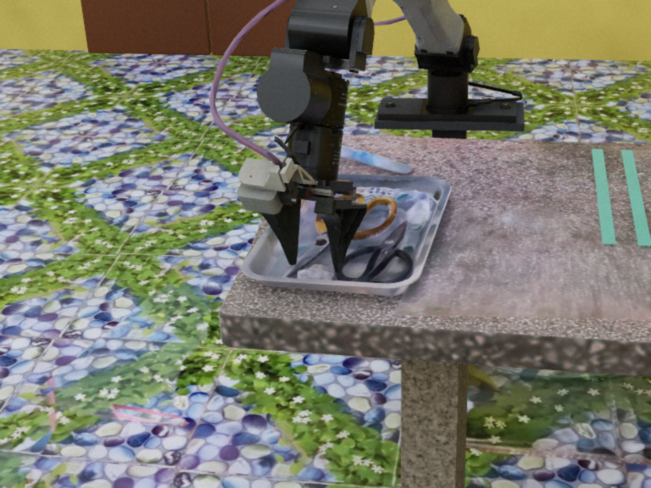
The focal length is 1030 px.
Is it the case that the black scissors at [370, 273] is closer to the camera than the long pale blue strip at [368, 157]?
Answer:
yes
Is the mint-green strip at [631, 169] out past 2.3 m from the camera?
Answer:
no
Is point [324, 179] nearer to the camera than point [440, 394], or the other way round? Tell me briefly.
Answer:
point [324, 179]
